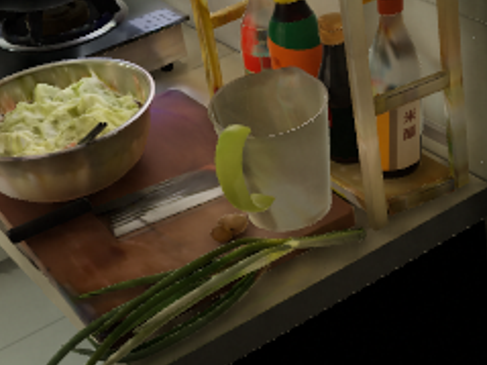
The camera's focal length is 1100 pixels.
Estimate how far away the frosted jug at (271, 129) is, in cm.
133.9
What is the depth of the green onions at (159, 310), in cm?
124.4
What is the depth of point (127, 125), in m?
1.408
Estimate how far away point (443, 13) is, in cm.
127.7
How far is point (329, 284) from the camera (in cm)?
130.0
